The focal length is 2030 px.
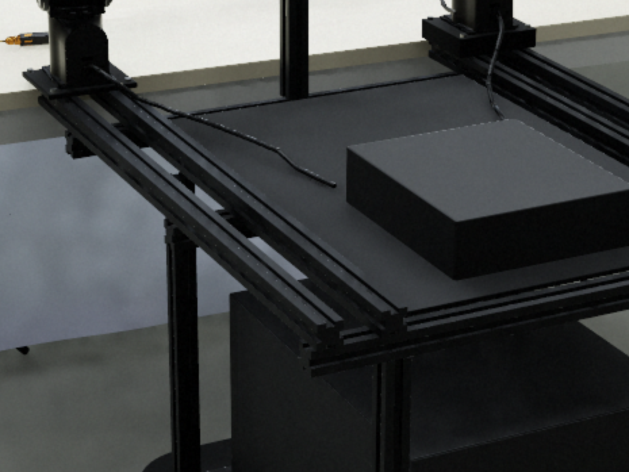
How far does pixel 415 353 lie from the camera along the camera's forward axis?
6.833ft

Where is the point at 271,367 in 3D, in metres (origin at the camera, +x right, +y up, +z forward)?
(-0.054, -0.165, 2.550)

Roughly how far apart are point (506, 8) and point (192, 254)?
1.947 ft

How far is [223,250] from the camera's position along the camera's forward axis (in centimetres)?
220.4

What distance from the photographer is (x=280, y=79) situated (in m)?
2.750

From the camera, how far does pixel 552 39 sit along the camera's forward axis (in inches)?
118.69

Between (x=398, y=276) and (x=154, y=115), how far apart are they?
1.783 ft

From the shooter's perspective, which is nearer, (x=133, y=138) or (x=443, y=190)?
(x=443, y=190)

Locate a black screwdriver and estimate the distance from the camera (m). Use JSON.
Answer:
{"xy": [37, 38], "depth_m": 2.884}

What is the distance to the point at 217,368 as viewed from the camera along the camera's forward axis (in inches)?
142.95

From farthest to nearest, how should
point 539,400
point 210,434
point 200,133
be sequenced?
1. point 210,434
2. point 200,133
3. point 539,400

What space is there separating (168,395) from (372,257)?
136.6 centimetres

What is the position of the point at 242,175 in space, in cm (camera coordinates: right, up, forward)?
(-8.7, 7.4, 246.3)

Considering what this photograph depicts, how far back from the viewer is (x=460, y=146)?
235.5cm

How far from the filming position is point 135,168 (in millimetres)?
2416

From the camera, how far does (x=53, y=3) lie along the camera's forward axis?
2.644m

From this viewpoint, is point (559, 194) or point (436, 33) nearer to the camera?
point (559, 194)

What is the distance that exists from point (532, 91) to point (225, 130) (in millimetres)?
426
